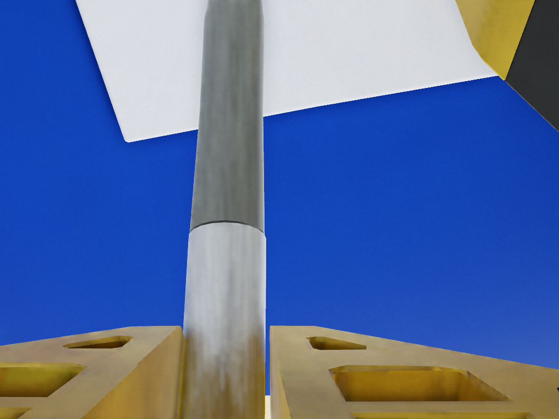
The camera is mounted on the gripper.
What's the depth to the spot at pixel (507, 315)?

Approximately 0.171 metres.

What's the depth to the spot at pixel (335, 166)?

Approximately 0.142 metres.

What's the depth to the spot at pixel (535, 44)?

Approximately 0.075 metres.

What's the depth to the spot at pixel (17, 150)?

Approximately 0.140 metres.

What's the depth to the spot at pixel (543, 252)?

Approximately 0.157 metres.

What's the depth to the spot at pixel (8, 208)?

Approximately 0.150 metres.

